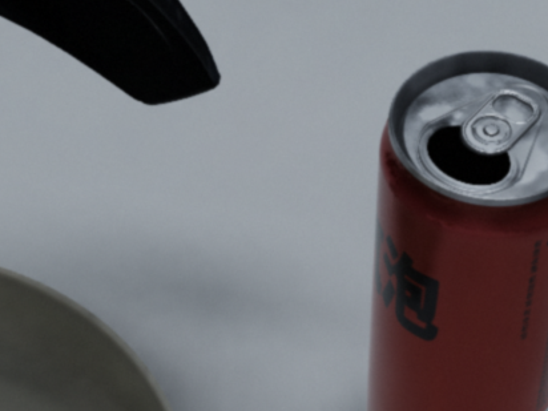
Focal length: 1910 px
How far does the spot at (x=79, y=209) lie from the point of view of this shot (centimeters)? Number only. 66.4
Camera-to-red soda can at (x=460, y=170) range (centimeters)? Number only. 54.1
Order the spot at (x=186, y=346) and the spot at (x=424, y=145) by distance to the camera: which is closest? spot at (x=424, y=145)
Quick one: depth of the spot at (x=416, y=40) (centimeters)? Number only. 71.9
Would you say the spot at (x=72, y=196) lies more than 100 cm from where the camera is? No.
